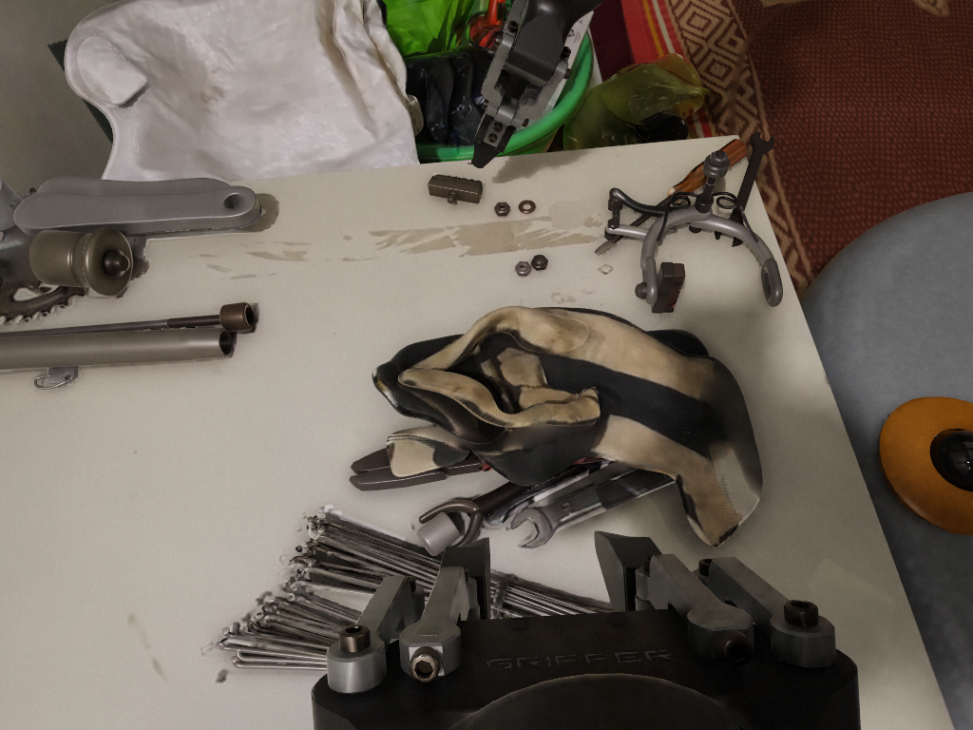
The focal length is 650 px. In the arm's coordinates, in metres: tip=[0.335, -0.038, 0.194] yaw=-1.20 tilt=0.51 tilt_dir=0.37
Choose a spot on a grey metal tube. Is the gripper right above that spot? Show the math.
Grey metal tube: pixel (54, 353)
Spot straight below the gripper: (536, 601)
Error right in the picture ≈ -0.307 m
Error up in the picture ≈ 0.172 m
Picture right, in the arm's axes = (cos(yaw), sin(yaw)) = (cos(-1.20), sin(-1.20)) = (0.362, -0.932)
Picture up, in the arm's axes = (-sin(yaw), cos(yaw)) = (0.932, 0.362)
Move = error right × picture right + error up × picture up = -0.307 × (0.362, -0.932) + 0.172 × (0.932, 0.362) = (0.049, 0.348) m
Goal = tip + move = (0.335, -0.038) + (0.049, 0.348) = (0.384, 0.310) m
Distance to move = √(0.049² + 0.348²) = 0.351 m
Lined up (within 0.02 m)? 0.351 ≥ 0.02, so no
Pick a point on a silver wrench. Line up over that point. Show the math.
Silver wrench: pixel (562, 513)
Spot straight below the gripper: (536, 601)
Error right in the picture ≈ 0.019 m
Error up in the picture ≈ 0.048 m
Picture right, in the arm's axes = (cos(yaw), sin(yaw)) = (cos(-1.20), sin(-1.20)) = (0.362, -0.932)
Picture up, in the arm's axes = (-sin(yaw), cos(yaw)) = (0.932, 0.362)
Move = error right × picture right + error up × picture up = 0.019 × (0.362, -0.932) + 0.048 × (0.932, 0.362) = (0.052, 0.000) m
Goal = tip + move = (0.335, -0.038) + (0.052, 0.000) = (0.387, -0.038) m
Distance to move = √(0.052² + 0.000²) = 0.052 m
Already lined up (within 0.02 m)? 0.052 ≥ 0.02, so no
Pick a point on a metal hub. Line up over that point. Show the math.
Metal hub: pixel (41, 255)
Spot straight below the gripper: (536, 601)
Error right in the picture ≈ -0.320 m
Error up in the picture ≈ 0.237 m
Picture right, in the arm's axes = (cos(yaw), sin(yaw)) = (cos(-1.20), sin(-1.20)) = (0.362, -0.932)
Picture up, in the arm's axes = (-sin(yaw), cos(yaw)) = (0.932, 0.362)
Move = error right × picture right + error up × picture up = -0.320 × (0.362, -0.932) + 0.237 × (0.932, 0.362) = (0.105, 0.384) m
Goal = tip + move = (0.335, -0.038) + (0.105, 0.384) = (0.440, 0.346) m
Distance to move = √(0.105² + 0.384²) = 0.398 m
Already lined up (within 0.02 m)? 0.398 ≥ 0.02, so no
